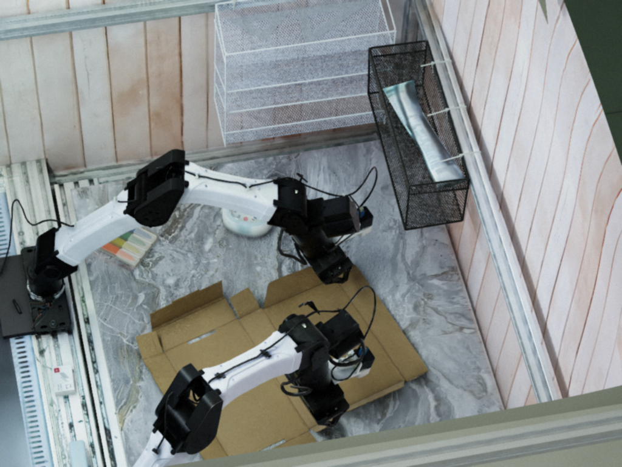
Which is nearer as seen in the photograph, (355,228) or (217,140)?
(355,228)

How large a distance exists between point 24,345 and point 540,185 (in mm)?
1068

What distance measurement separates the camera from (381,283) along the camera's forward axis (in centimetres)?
419.8

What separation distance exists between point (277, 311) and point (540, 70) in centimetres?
85.6

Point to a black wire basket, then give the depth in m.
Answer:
(386, 107), 3.960 m

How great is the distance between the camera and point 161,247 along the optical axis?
4237 mm

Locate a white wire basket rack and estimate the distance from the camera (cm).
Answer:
(357, 47), 404.0 cm

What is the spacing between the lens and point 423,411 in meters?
4.032

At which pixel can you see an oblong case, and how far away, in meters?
(74, 449), 3.927 meters

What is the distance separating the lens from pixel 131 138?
4.367 metres

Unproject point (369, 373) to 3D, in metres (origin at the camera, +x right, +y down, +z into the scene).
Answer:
(0.108, 0.261, 4.070)

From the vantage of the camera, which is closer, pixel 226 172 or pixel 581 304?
pixel 581 304

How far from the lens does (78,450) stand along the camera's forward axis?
12.878 feet

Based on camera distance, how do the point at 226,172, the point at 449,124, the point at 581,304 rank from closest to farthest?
the point at 581,304
the point at 449,124
the point at 226,172

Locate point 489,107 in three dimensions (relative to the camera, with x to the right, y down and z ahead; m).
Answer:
(0.316, -0.222, 3.864)

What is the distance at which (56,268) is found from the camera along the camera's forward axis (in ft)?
13.245

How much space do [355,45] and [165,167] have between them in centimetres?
54.2

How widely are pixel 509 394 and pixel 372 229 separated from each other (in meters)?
0.472

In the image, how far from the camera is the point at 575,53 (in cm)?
333.7

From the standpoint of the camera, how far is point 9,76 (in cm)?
414.3
